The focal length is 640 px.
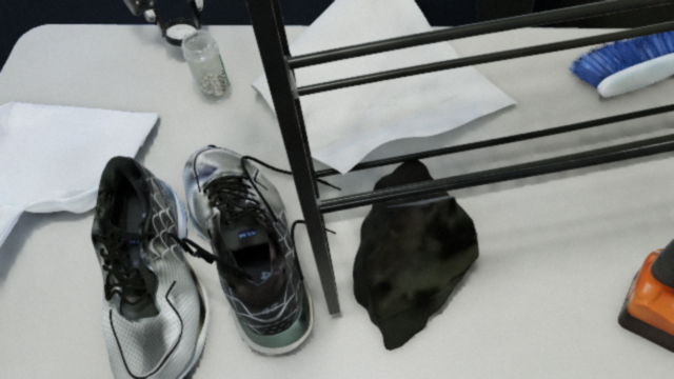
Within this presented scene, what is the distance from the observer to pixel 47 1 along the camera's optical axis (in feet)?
8.072

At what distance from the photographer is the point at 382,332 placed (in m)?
0.706

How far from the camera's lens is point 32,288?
78.9cm

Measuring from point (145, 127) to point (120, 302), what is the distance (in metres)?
0.274

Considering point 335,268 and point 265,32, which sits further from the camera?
point 335,268

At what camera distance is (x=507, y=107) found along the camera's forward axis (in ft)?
2.884

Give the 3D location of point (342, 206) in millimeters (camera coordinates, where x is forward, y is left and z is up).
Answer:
(614, -6, -17)

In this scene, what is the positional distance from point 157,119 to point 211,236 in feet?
0.965

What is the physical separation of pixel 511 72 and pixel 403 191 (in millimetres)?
388

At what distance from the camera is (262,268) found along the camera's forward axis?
74.7cm

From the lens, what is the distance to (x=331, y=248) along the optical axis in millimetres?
783

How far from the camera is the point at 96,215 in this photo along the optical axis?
72.8 cm

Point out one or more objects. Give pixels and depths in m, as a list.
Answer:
- small clear jar (207, 85): 0.897 m
- black wire rack (289, 100): 0.423 m
- running shoe (216, 200): 0.732 m

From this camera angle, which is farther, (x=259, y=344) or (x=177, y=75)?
(x=177, y=75)

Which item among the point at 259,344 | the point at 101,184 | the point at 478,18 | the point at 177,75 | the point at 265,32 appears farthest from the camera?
the point at 478,18

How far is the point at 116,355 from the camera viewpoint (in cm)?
67.9

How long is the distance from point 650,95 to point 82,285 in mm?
781

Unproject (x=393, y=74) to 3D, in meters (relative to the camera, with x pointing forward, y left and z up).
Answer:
(0.600, -0.053, 0.108)
